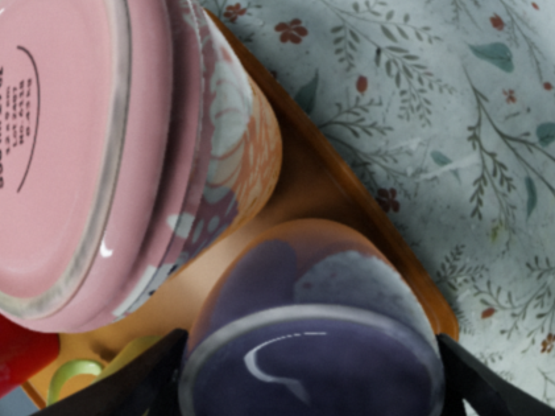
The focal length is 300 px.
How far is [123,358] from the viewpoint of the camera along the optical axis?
145mm

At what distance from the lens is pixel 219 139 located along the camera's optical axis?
0.165ft

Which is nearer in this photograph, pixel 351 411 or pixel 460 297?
pixel 351 411

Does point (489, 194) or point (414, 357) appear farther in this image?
point (489, 194)

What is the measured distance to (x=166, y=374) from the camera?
0.245 feet

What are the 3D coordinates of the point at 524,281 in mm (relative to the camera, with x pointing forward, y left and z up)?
(143, -158, -48)

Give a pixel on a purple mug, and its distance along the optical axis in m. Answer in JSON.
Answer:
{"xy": [368, 370], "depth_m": 0.064}

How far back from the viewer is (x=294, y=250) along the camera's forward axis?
8.8 cm

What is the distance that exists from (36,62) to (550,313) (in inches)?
11.06

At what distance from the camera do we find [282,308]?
6.2 cm

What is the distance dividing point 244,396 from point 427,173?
0.136 meters

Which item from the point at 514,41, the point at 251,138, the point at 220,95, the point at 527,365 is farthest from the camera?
the point at 527,365

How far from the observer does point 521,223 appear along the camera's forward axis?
5.50 inches

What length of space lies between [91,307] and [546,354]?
0.908 feet

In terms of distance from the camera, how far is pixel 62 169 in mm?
39

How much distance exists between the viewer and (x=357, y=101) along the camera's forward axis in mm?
145

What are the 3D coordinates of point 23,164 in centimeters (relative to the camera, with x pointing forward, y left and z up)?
(4.2, 4.8, 0.8)

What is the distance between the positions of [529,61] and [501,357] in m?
0.201
